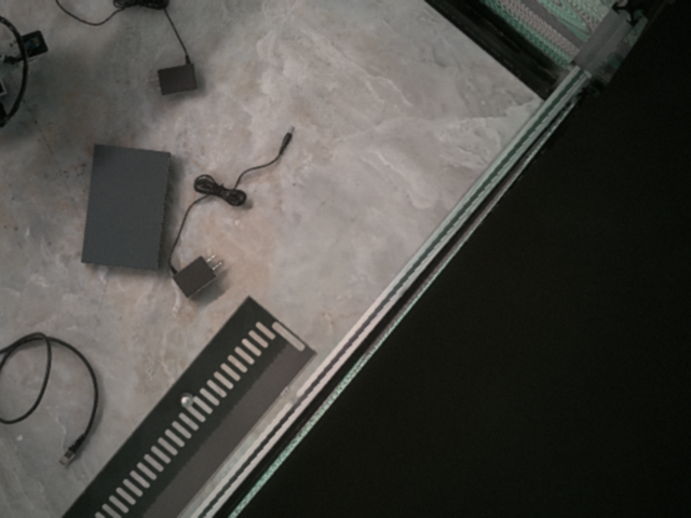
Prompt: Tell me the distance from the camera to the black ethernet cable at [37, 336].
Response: 4.30 metres.

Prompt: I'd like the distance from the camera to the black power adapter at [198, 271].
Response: 4.28 metres.

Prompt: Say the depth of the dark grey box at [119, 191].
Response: 4.28 metres.

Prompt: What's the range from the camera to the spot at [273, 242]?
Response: 4.30 metres.

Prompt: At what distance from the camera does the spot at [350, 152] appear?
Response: 4.30 metres.

